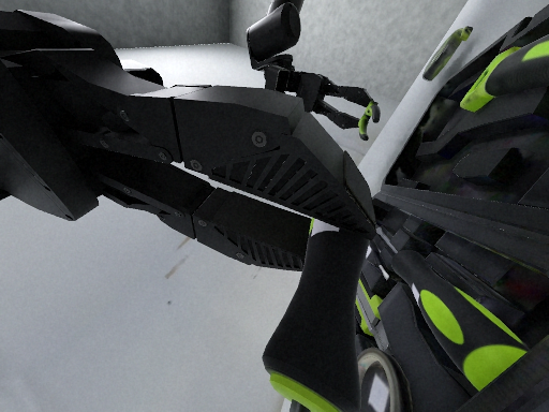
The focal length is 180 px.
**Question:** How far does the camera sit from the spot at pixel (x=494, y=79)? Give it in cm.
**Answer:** about 13.7 cm

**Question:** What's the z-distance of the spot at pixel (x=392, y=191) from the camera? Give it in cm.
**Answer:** about 21.1 cm

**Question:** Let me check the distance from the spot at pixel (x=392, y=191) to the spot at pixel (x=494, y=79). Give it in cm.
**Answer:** about 11.4 cm

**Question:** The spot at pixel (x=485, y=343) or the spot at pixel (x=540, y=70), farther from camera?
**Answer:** the spot at pixel (x=540, y=70)

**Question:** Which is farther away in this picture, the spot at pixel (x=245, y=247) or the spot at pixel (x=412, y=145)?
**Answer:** the spot at pixel (x=412, y=145)

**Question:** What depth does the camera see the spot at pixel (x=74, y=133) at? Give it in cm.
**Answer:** about 7.0 cm

